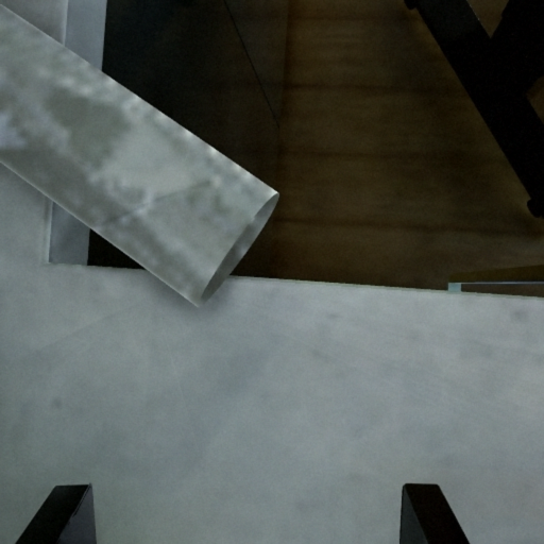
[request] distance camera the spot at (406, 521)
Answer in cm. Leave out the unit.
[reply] 10.5
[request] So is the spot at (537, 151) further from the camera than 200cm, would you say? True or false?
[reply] False
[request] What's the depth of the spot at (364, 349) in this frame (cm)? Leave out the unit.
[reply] 20.1
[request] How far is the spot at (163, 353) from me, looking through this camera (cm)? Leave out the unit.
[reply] 21.1
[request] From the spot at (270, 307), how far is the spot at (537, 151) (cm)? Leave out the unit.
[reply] 96.3
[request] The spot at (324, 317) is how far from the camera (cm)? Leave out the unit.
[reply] 20.3
